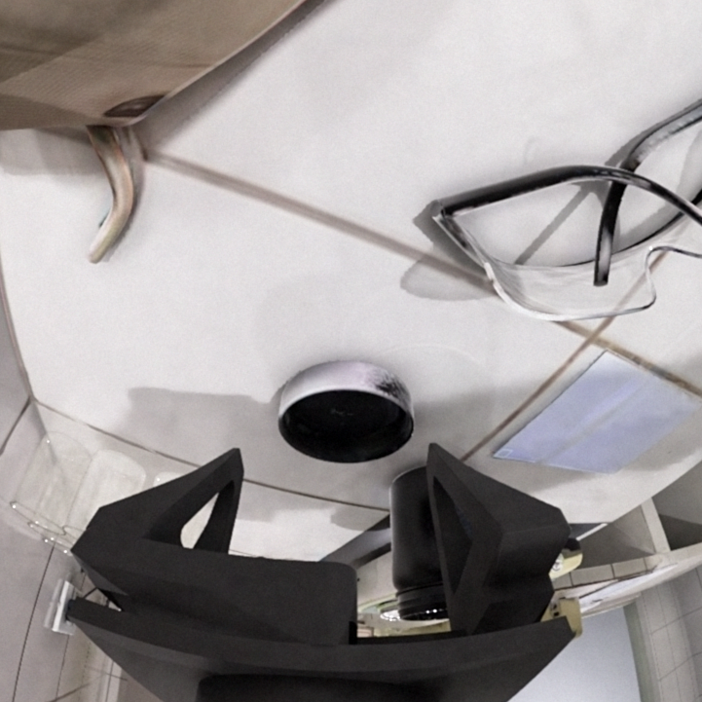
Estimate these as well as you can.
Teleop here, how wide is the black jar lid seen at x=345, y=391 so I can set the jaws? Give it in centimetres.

6.0 cm.

